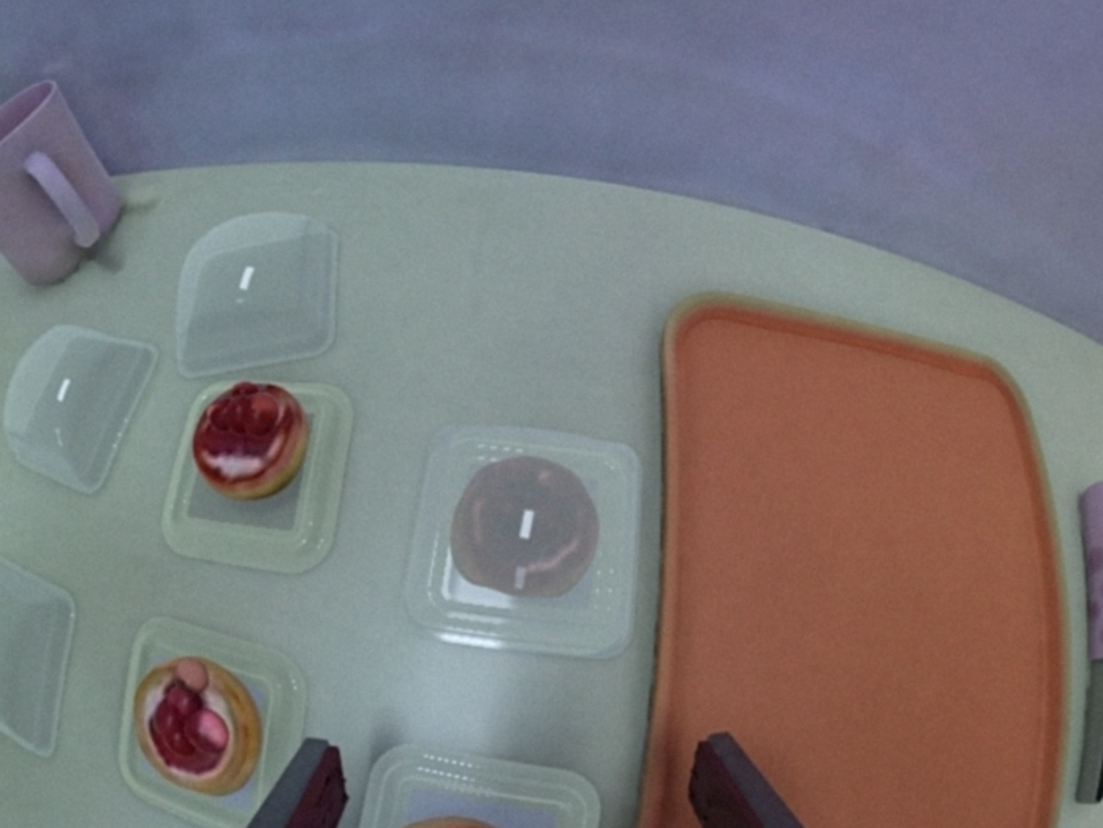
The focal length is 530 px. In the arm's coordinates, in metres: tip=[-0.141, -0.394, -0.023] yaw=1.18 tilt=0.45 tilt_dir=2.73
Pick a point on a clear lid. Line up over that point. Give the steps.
Clear lid: pixel (572, 515)
Going straight down, the gripper lands at: (512, 744)
Offset right in the picture ≈ 0.015 m
Offset up in the picture ≈ 0.063 m
Picture right, in the arm's axes = (cos(yaw), sin(yaw)) = (cos(1.18), sin(1.18)) = (0.381, 0.925)
Picture up, in the arm's axes = (-sin(yaw), cos(yaw)) = (-0.925, 0.381)
Move = offset right * picture right + offset up * picture up = 0.015 * (0.381, 0.925) + 0.063 * (-0.925, 0.381) = (-0.053, 0.038) m
Target = tip + move = (-0.141, -0.394) + (-0.053, 0.038) = (-0.194, -0.356) m
Length of the move = sqrt((-0.053)^2 + 0.038^2) = 0.065 m
Already lined up (within 0.02 m)? 0.065 >= 0.02, so no
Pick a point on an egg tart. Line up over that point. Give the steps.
Egg tart: pixel (204, 733)
Going straight down, the gripper lands at: (512, 744)
Offset right in the picture ≈ -0.086 m
Offset up in the picture ≈ -0.002 m
Picture right, in the arm's axes = (cos(yaw), sin(yaw)) = (cos(1.18), sin(1.18)) = (0.381, 0.925)
Picture up, in the arm's axes = (-sin(yaw), cos(yaw)) = (-0.925, 0.381)
Move = offset right * picture right + offset up * picture up = -0.086 * (0.381, 0.925) + (-0.002) * (-0.925, 0.381) = (-0.031, -0.080) m
Target = tip + move = (-0.141, -0.394) + (-0.031, -0.080) = (-0.172, -0.474) m
Length of the move = sqrt((-0.031)^2 + (-0.080)^2) = 0.086 m
Already lined up (within 0.02 m)? 0.086 >= 0.02, so no
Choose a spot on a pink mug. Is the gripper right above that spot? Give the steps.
Pink mug: pixel (22, 143)
Going straight down, the gripper lands at: (512, 744)
Offset right in the picture ≈ -0.233 m
Offset up in the picture ≈ 0.213 m
Picture right, in the arm's axes = (cos(yaw), sin(yaw)) = (cos(1.18), sin(1.18)) = (0.381, 0.925)
Picture up, in the arm's axes = (-sin(yaw), cos(yaw)) = (-0.925, 0.381)
Move = offset right * picture right + offset up * picture up = -0.233 * (0.381, 0.925) + 0.213 * (-0.925, 0.381) = (-0.286, -0.134) m
Target = tip + move = (-0.141, -0.394) + (-0.286, -0.134) = (-0.427, -0.528) m
Length of the move = sqrt((-0.286)^2 + (-0.134)^2) = 0.316 m
Lined up (within 0.02 m)? 0.316 >= 0.02, so no
